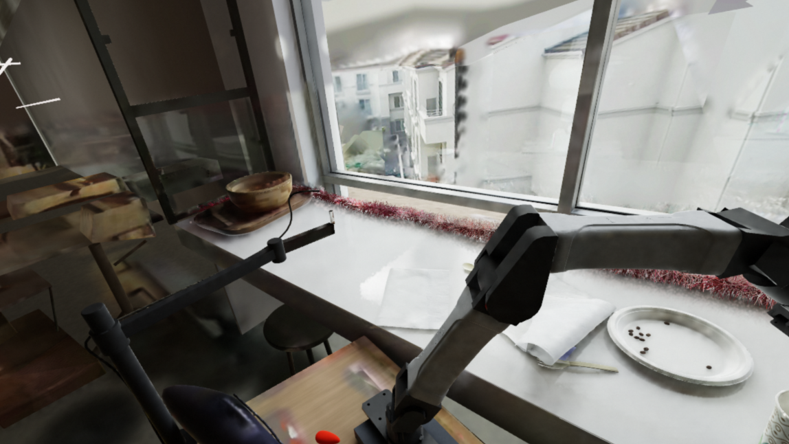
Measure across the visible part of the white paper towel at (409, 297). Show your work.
True size ~ 18.3 cm
Edges: (382, 296), (448, 300)
Apparent size = sqrt((448 - 382)**2 + (300 - 296)**2) = 66 px
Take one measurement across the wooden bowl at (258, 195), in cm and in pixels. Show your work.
True size ~ 31.0 cm
Edges: (229, 198), (292, 186)
Apparent size = sqrt((292 - 229)**2 + (198 - 186)**2) = 64 px
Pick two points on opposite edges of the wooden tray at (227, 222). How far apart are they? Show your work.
True size ~ 46.3 cm
Edges: (193, 218), (284, 216)
Apparent size = sqrt((284 - 193)**2 + (218 - 216)**2) = 91 px
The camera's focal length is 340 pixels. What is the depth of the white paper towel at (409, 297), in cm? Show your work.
Depth = focal length * true size / apparent size = 340 * 18.3 / 66 = 94.3 cm
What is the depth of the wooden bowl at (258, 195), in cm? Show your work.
Depth = focal length * true size / apparent size = 340 * 31.0 / 64 = 164.7 cm
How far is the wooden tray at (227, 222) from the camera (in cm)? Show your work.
Depth = focal length * true size / apparent size = 340 * 46.3 / 91 = 173.0 cm
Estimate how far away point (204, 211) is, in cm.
173.4
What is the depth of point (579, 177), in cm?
112.9
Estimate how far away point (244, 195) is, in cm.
159.9
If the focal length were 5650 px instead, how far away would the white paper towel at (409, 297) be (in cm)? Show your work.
Depth = focal length * true size / apparent size = 5650 * 18.3 / 66 = 1566.6 cm
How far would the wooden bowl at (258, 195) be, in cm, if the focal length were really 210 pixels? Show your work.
Depth = focal length * true size / apparent size = 210 * 31.0 / 64 = 101.7 cm
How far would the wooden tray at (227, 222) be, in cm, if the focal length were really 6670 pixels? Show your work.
Depth = focal length * true size / apparent size = 6670 * 46.3 / 91 = 3393.6 cm
